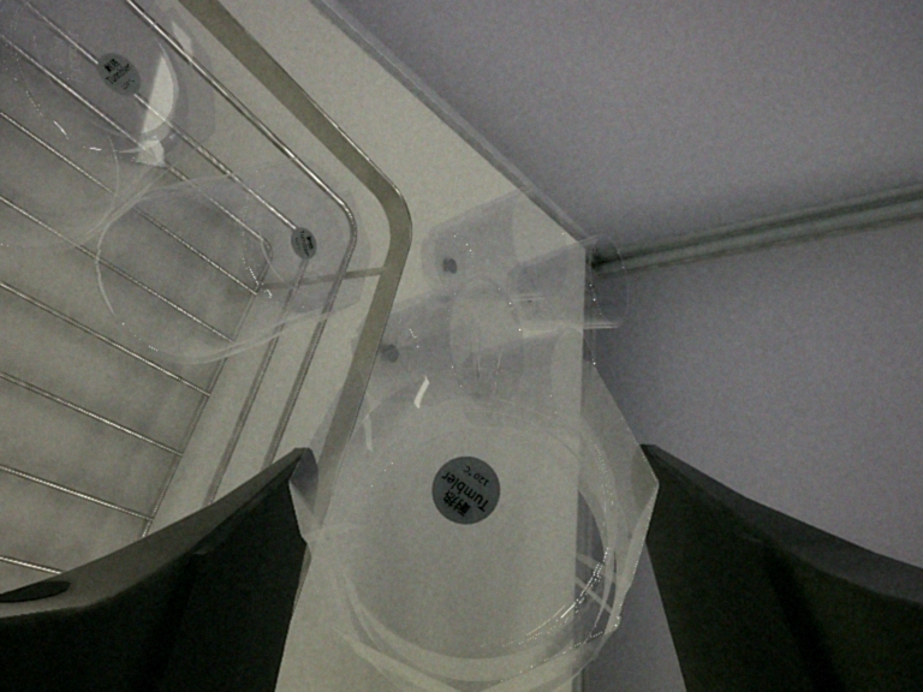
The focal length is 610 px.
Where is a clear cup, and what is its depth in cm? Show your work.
Position in the image: (436, 573)
Opposite edges: (299, 462), (635, 569)
Apparent size = √((635 − 299)² + (569 − 462)²) = 353 px
Physical size ≈ 6.1 cm
Depth = focal length × physical size / apparent size = 610 × 6.1 / 353 = 10.5 cm
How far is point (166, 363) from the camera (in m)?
0.305
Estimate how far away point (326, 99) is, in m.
0.413
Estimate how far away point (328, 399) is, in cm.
38.6
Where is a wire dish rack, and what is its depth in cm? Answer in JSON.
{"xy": [237, 36], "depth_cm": 23.0}
